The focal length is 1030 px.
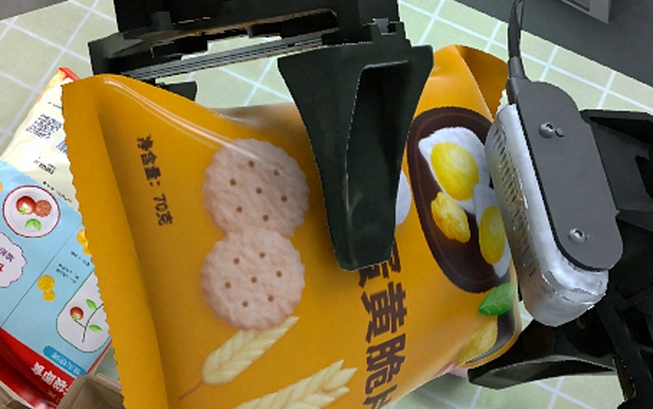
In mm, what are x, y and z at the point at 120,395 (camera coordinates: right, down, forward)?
(-106, 98, 524)

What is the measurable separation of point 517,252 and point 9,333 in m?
0.383

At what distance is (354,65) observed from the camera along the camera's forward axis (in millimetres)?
310

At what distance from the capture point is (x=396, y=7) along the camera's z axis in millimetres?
328

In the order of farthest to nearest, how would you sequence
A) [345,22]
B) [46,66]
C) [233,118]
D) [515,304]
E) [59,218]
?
[46,66] > [59,218] > [515,304] > [233,118] > [345,22]

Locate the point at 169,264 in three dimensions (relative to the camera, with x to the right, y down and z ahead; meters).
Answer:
(-0.051, 0.019, 0.333)

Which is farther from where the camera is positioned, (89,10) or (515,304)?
(89,10)

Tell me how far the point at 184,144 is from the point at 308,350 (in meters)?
0.080

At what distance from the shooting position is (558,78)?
2.600 feet

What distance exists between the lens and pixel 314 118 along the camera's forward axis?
12.60 inches

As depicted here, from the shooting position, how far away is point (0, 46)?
0.773 m

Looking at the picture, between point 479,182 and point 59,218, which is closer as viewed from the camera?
point 479,182

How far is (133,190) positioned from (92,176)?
0.046ft

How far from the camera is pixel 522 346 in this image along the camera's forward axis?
0.436m

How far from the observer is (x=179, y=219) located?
12.93 inches

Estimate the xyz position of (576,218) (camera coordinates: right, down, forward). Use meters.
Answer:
(0.085, 0.005, 0.349)

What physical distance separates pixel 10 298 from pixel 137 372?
12.82 inches

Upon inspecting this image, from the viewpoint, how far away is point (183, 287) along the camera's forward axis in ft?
1.095

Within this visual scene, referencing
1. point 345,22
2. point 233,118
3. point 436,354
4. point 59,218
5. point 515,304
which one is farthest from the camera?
point 59,218

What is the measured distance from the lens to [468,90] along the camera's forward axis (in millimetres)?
418

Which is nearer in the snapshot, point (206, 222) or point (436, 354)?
point (206, 222)

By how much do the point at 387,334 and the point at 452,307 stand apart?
0.108 feet

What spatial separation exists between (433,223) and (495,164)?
0.034 meters
